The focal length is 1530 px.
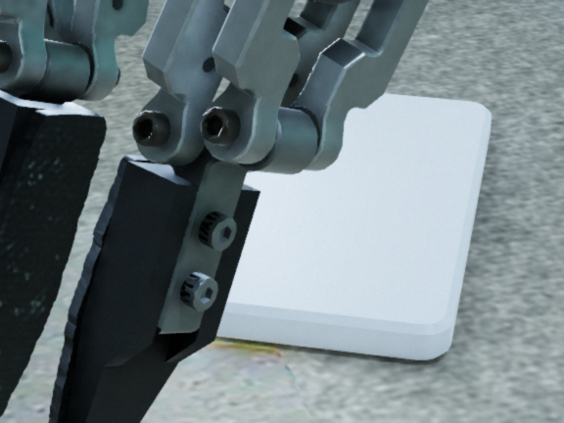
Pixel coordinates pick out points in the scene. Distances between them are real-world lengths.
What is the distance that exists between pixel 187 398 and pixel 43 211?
0.133 meters

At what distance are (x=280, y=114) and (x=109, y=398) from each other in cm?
5.4

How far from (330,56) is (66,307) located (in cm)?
20.5

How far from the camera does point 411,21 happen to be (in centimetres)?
23.5

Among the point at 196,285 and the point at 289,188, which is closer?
the point at 196,285

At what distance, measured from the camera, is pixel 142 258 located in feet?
0.759

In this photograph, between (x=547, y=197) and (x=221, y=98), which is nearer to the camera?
(x=221, y=98)

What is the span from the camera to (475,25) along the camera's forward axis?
2.019 feet

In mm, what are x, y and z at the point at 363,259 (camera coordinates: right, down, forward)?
(23, 13, 421)

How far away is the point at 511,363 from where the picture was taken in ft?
1.304

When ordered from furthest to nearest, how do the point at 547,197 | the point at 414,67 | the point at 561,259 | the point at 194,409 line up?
the point at 414,67
the point at 547,197
the point at 561,259
the point at 194,409

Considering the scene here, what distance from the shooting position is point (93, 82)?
0.857 ft

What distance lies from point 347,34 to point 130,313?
38.5 cm

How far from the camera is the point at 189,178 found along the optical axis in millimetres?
233

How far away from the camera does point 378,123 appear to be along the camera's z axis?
502mm

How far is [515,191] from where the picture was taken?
485 mm

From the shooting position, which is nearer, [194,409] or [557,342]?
[194,409]

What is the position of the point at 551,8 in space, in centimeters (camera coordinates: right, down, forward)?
(11.2, -8.4, 63.5)

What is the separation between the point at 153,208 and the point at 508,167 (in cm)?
28.6

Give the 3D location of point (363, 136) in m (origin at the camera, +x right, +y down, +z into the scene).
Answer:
(0.026, -0.024, 0.493)

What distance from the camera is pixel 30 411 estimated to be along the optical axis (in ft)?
1.233

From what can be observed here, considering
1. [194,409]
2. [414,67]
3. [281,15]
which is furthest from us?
[414,67]

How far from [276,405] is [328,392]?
0.047 ft
